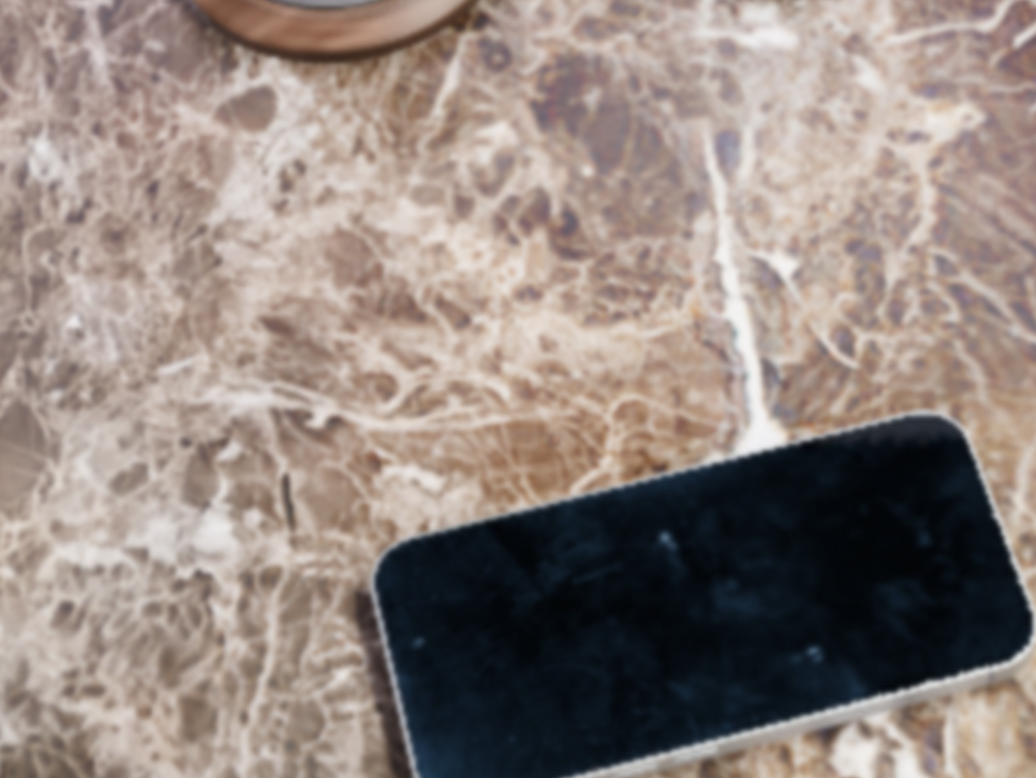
* **object length the black phone near x=867, y=587:** 14.7 cm
